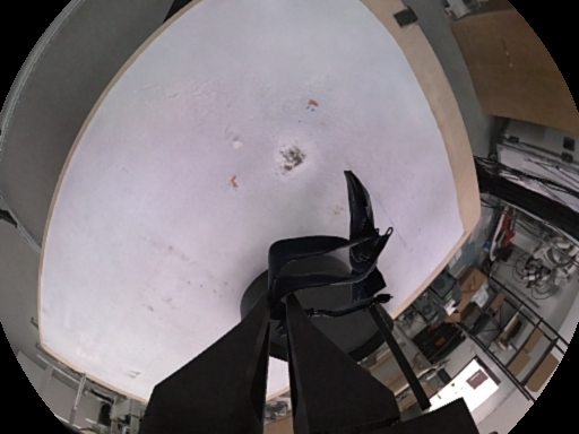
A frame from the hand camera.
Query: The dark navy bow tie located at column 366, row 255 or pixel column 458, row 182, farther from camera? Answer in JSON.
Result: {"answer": "pixel column 458, row 182"}
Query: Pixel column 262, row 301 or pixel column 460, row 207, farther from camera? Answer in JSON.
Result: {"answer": "pixel column 460, row 207"}
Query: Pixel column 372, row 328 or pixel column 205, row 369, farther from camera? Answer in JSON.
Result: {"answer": "pixel column 372, row 328"}
